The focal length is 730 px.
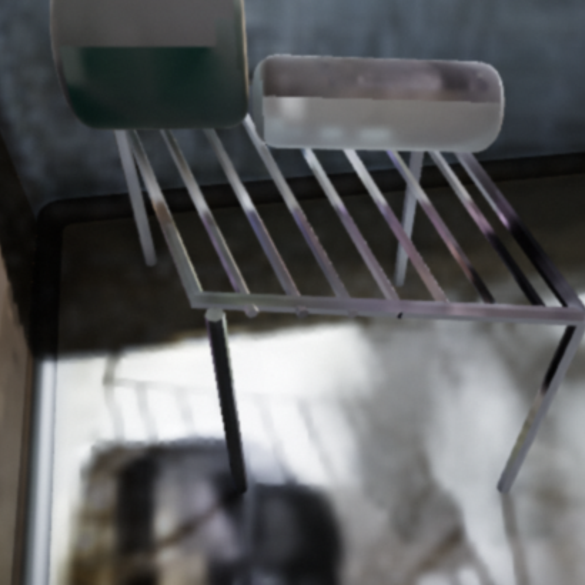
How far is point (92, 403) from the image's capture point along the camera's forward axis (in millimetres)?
323

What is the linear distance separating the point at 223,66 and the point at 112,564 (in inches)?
7.16

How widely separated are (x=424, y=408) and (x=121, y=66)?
0.188 metres

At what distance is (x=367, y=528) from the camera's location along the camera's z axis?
0.287 m

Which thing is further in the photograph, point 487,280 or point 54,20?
point 487,280

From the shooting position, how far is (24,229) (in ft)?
1.165

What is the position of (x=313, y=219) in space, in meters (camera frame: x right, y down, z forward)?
(0.012, -0.039, 0.392)

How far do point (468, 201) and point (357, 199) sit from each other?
164mm

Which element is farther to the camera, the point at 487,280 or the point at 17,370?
the point at 487,280

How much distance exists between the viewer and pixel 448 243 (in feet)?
0.750

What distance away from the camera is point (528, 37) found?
35.4cm

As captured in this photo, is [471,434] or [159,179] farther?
[159,179]

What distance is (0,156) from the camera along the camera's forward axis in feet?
1.099

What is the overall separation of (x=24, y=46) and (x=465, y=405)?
24.6 centimetres

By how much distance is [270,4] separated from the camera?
1.075 ft

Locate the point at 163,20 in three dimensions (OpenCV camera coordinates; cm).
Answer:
(-3.7, -7.9, 21.8)

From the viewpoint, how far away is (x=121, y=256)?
376 millimetres

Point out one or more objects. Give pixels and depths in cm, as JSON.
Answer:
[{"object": "metal rack", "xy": [214, 320], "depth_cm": 21.2}]
